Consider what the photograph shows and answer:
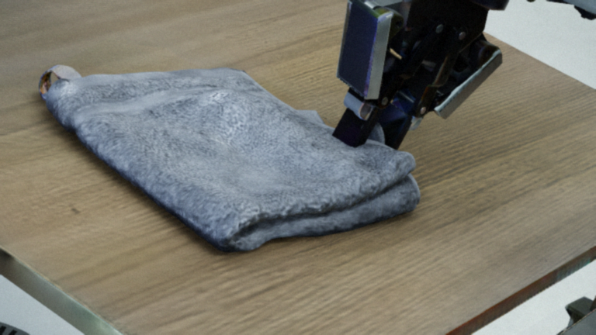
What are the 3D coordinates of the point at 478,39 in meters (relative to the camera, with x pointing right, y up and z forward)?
(0.119, 0.085, 1.064)

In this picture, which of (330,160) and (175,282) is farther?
(330,160)

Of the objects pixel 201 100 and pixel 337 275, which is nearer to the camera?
pixel 337 275

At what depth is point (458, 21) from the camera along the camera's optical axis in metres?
1.03

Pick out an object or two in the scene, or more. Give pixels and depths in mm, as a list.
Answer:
- grey towel [210,133]: 1003 mm

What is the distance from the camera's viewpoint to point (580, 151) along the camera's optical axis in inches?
47.53

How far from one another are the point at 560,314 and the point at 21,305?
0.86 m

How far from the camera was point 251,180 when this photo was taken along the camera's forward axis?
0.97 m

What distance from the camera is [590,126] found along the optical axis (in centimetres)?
125.7

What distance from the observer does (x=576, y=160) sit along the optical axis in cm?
119.0

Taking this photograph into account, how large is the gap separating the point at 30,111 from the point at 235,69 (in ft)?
0.53

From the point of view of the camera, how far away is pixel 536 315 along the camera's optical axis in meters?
2.46

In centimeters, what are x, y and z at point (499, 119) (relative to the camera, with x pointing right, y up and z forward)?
(15.2, 3.7, 122.0)

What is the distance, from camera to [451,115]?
1.20 metres

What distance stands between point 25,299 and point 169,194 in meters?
1.22

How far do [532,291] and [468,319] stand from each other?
0.09 m

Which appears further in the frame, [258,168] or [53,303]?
[258,168]

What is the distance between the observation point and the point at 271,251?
94.4 cm
